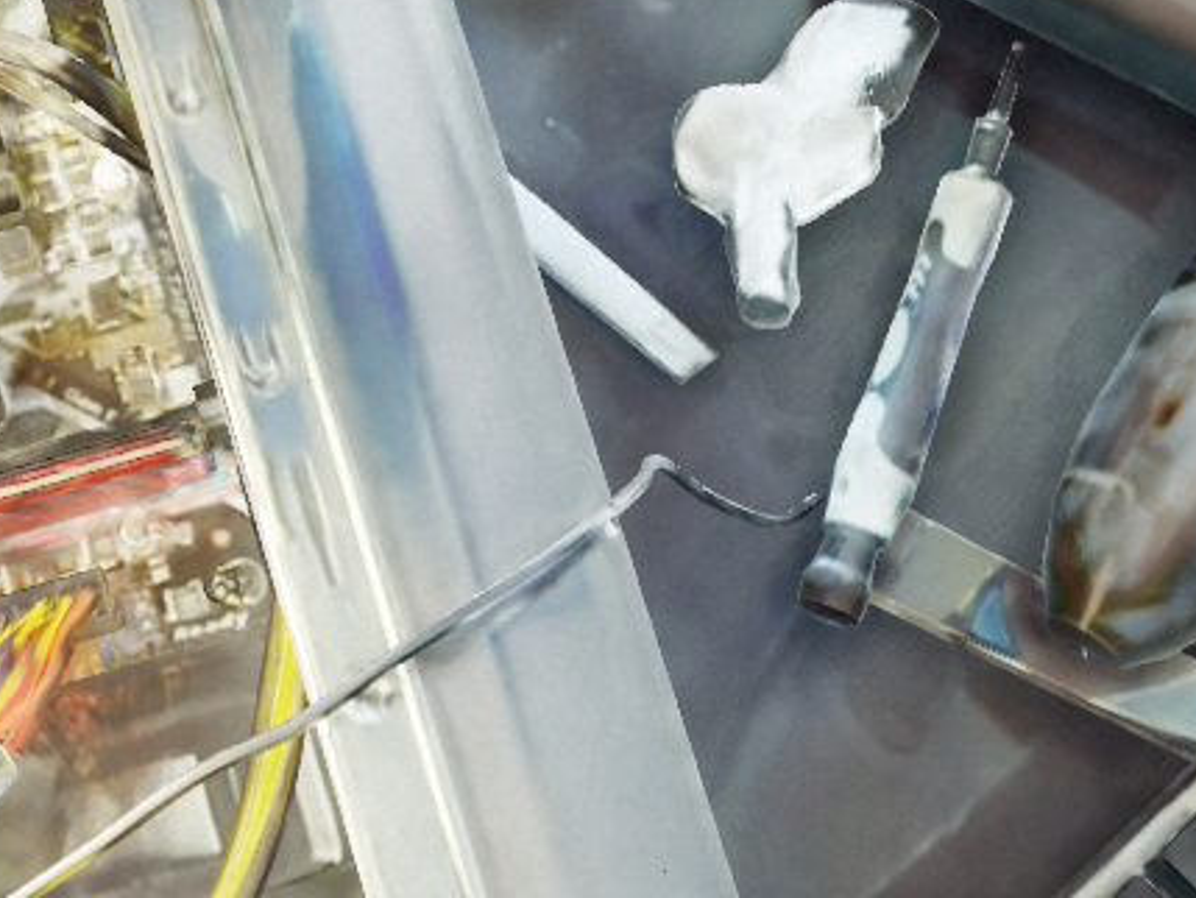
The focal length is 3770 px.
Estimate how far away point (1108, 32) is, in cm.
79.8
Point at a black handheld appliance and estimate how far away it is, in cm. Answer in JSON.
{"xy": [1130, 567], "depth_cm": 75.2}
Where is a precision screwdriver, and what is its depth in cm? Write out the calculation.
Position in the image: (890, 439)
Opposite edges: (827, 621), (1020, 42)
Apparent size = √((1020 - 827)² + (621 - 42)²) = 610 px
Actual size ≈ 13.6 cm
Depth = focal length × actual size / apparent size = 3770 × 13.6 / 610 = 84.1 cm
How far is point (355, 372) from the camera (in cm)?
60.8
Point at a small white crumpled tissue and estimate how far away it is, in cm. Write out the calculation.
Position in the image: (821, 85)
Opposite edges: (707, 89), (866, 183)
Apparent size = √((866 - 707)² + (183 - 89)²) = 185 px
Actual size ≈ 4.0 cm
Depth = focal length × actual size / apparent size = 3770 × 4.0 / 185 = 81.5 cm
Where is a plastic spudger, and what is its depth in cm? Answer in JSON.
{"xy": [650, 333], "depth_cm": 80.5}
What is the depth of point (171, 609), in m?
0.769
